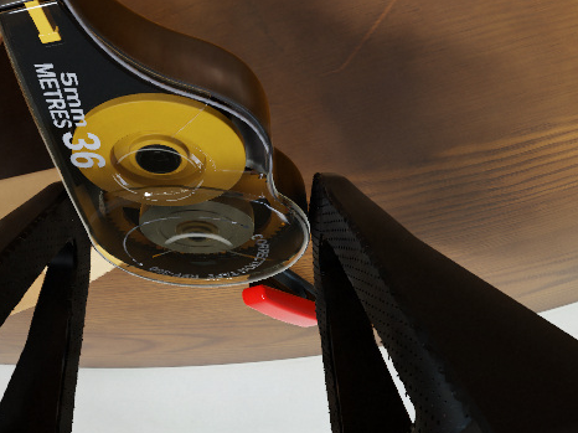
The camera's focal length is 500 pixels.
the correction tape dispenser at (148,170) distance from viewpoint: 78 mm
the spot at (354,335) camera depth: 93 mm
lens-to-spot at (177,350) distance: 601 mm
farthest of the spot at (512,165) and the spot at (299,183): The spot at (512,165)
